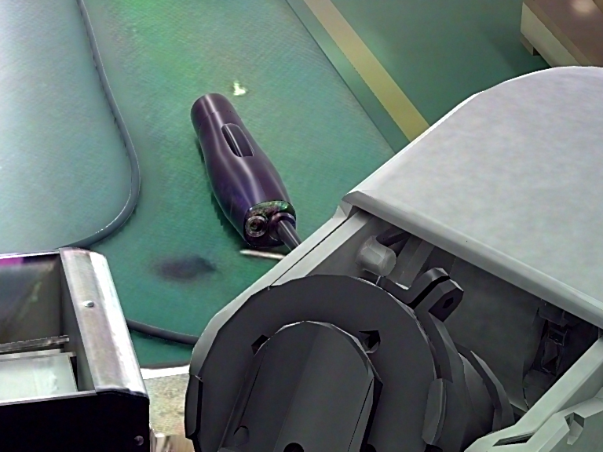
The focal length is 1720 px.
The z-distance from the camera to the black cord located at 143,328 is 1037 millimetres.
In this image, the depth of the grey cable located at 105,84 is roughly 1384 millimetres.
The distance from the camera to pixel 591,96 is 495 millimetres.
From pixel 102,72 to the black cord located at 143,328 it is 420 millimetres.
